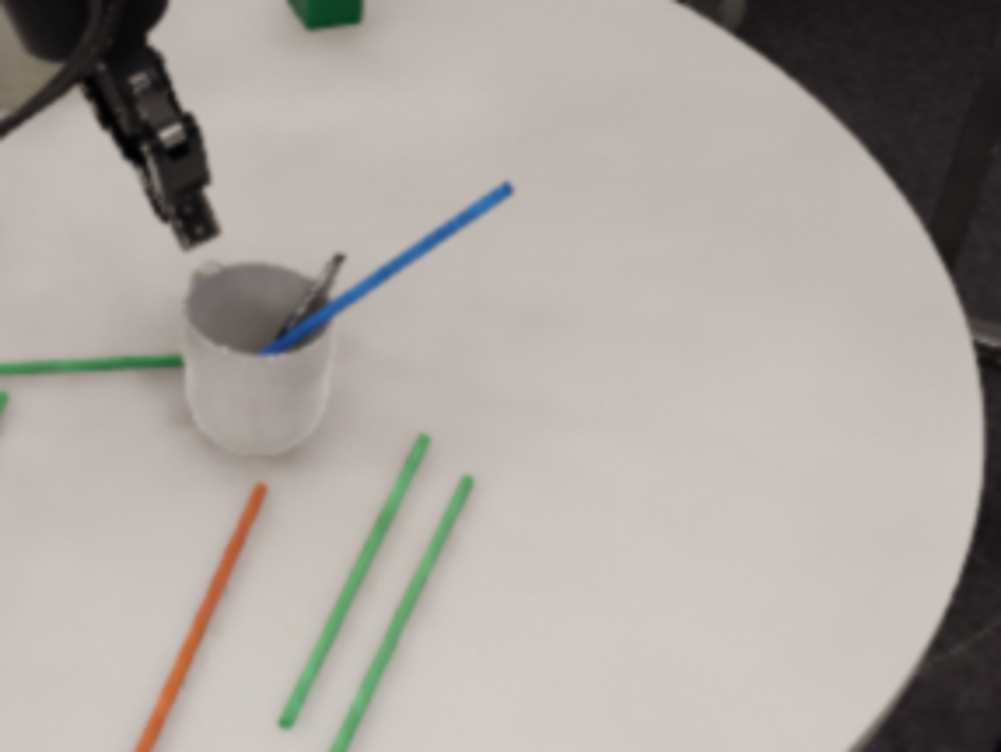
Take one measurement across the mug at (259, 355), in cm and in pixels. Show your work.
Actual size ≈ 12.1 cm
Opposite edges: (259, 263), (259, 458)
Size in pixels = 458 - 263 = 195 px
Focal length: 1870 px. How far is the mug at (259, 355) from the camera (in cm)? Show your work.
Depth = focal length × actual size / size in pixels = 1870 × 12.1 / 195 = 116.0 cm
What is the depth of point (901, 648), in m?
1.117
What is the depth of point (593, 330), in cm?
130.1
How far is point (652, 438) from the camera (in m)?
1.227
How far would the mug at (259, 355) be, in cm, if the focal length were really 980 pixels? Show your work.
Depth = focal length × actual size / size in pixels = 980 × 12.1 / 195 = 60.8 cm
